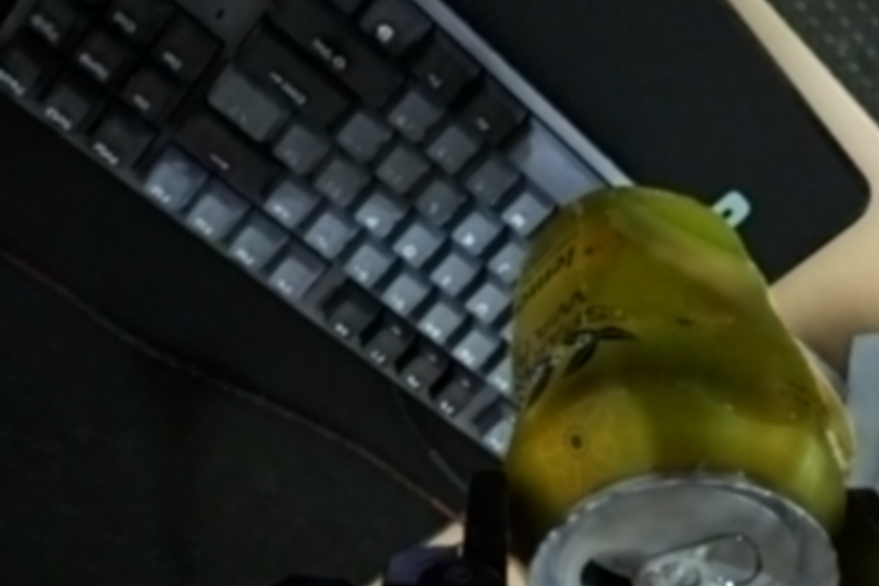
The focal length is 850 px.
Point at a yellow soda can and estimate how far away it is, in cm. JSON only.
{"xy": [626, 508], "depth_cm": 14.3}
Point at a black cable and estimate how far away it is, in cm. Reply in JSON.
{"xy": [391, 387], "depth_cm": 40.1}
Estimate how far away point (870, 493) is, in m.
0.156
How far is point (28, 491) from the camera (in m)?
0.441
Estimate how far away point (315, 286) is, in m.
0.352
